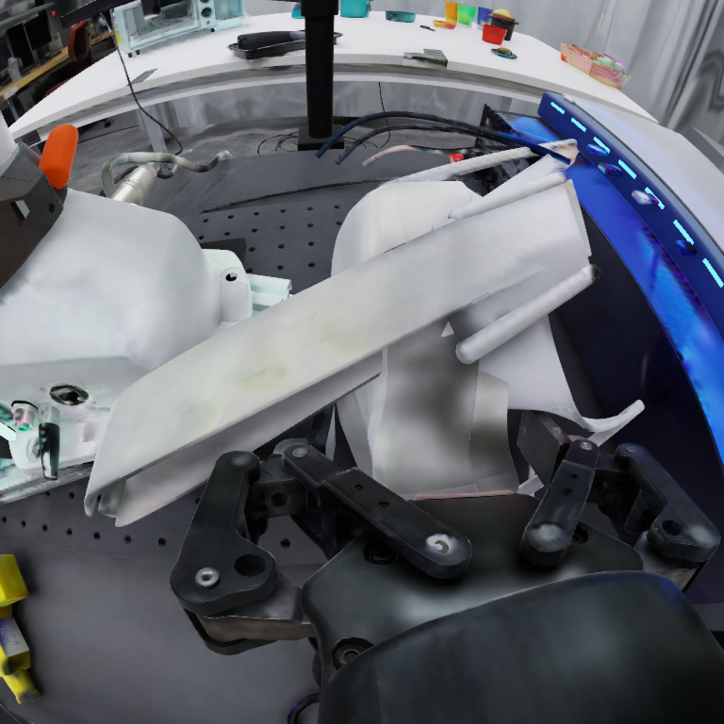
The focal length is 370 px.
A straight line from the laptop near <653, 164> to the toy basket near <568, 53> would be 105cm long.
A straight line from the black tray near <260, 52> to the white headset near <454, 313> would be 75cm long.
A straight line from the spot at pixel <571, 372> to the spot at pixel <116, 230> would be 32cm long.
A straight line from the spot at pixel <359, 162> to the spot at pixel <50, 526> would be 46cm long.
A straight line from the spot at pixel <601, 97> to the spot at pixel <723, 473> would be 94cm long.
